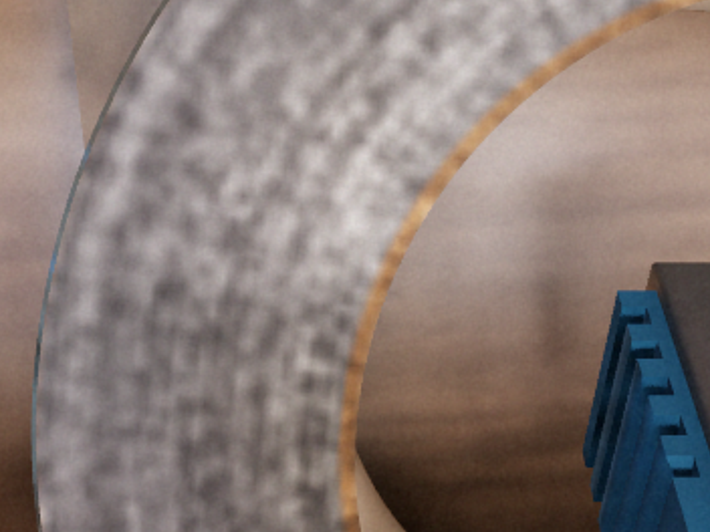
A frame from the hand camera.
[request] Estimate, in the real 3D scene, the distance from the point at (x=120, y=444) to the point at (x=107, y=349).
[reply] 0.8 centimeters
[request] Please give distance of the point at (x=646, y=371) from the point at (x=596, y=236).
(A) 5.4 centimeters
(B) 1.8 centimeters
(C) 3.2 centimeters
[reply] (A) 5.4 centimeters
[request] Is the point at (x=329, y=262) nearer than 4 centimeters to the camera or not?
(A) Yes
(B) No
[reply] (B) No
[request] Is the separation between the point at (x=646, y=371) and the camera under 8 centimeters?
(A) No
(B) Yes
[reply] (A) No
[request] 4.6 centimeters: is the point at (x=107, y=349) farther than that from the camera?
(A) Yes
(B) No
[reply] (A) Yes
